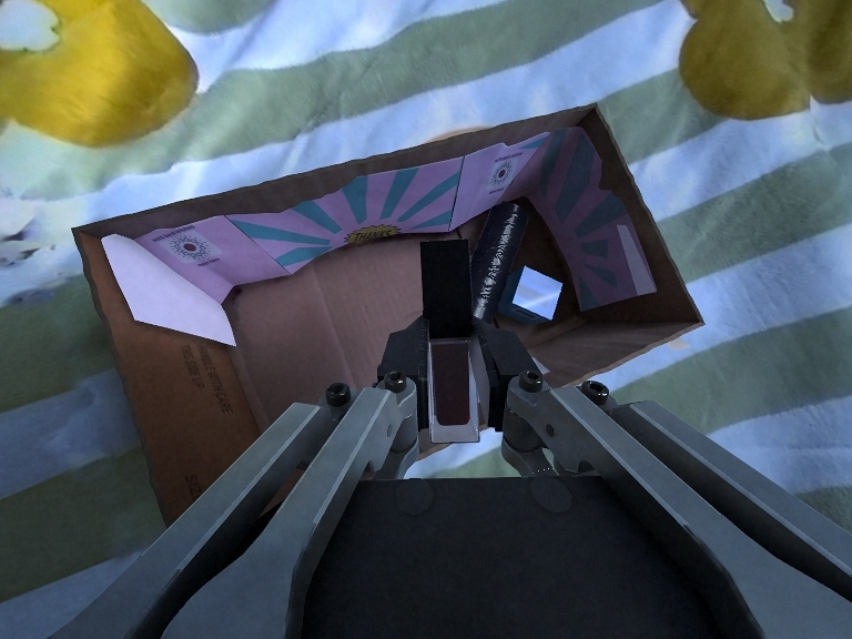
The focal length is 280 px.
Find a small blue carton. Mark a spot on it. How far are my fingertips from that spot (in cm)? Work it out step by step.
Where the fingertips would meet: at (447, 320), depth ≈ 13.3 cm
Small blue carton: at (535, 288), depth ≈ 23.0 cm
Ahead = object depth - fingertip depth = 23.0 - 13.3 = 9.7 cm
Right of the fingertips ≈ 8.1 cm
Down from the fingertips ≈ -2.6 cm
Distance = sqrt(ahead^2 + right^2 + down^2) = sqrt(9.7^2 + 8.1^2 + (-2.6)^2) = 12.9 cm
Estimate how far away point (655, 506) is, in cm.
3.5
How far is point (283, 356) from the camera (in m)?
0.227
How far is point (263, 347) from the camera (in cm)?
22.5
